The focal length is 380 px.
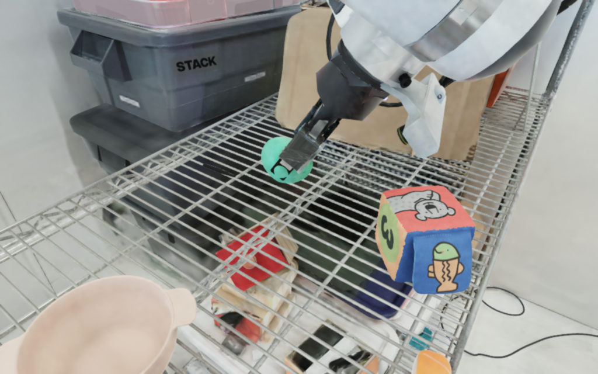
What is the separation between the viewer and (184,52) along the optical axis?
79.6cm

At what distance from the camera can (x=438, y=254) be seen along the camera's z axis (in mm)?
386

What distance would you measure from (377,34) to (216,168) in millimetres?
362

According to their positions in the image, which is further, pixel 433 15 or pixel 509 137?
pixel 509 137

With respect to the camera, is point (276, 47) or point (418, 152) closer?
point (418, 152)

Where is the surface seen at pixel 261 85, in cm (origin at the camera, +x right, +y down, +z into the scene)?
(-10.5, -28.9, 107.0)

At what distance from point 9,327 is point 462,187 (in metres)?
1.132

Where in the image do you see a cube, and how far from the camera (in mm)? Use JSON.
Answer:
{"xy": [411, 241], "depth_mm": 388}

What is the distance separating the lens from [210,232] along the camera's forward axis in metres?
1.083

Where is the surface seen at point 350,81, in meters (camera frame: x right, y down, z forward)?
(0.050, -0.103, 0.370)

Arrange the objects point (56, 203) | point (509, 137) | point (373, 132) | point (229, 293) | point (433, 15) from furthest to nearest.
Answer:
point (229, 293), point (509, 137), point (373, 132), point (56, 203), point (433, 15)

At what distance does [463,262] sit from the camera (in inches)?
15.35

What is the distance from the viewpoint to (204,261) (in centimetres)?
115.4

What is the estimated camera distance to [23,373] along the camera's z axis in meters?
0.292

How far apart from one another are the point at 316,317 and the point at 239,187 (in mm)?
850

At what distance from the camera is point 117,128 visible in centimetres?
100.2

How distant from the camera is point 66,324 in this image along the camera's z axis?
347mm

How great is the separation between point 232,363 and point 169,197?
42.2 cm
